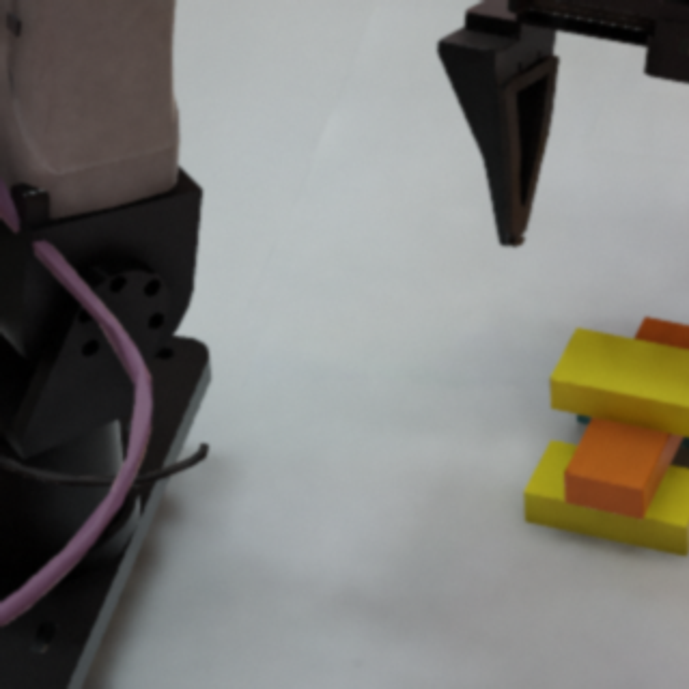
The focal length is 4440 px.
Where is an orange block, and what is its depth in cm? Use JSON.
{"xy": [627, 485], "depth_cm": 151.2}
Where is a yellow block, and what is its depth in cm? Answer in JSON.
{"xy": [599, 384], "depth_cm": 153.0}
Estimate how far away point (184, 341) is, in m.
1.543
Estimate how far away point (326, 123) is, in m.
1.722
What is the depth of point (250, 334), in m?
1.624
